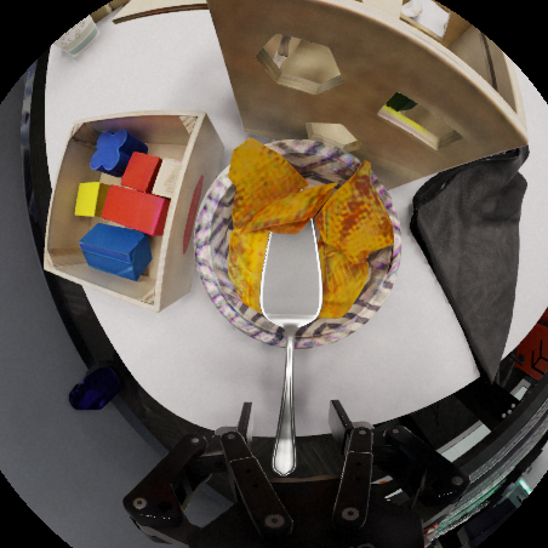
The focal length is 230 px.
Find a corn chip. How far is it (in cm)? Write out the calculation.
Position in the image: (283, 209)
Edges: (240, 235), (324, 194)
Size in the image = √((324 - 240)² + (235 - 194)²) = 93 px
Real size ≈ 6.6 cm
Depth = focal length × real size / size in the image = 230 × 6.6 / 93 = 16.3 cm
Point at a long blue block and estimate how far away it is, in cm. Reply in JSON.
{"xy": [119, 257], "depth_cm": 14.2}
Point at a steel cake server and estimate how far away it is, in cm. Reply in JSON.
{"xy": [283, 285], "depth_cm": 16.2}
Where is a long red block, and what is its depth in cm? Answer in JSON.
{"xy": [148, 207], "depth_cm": 14.3}
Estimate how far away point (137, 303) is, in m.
0.129
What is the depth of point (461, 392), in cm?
33.2
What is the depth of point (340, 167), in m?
0.139
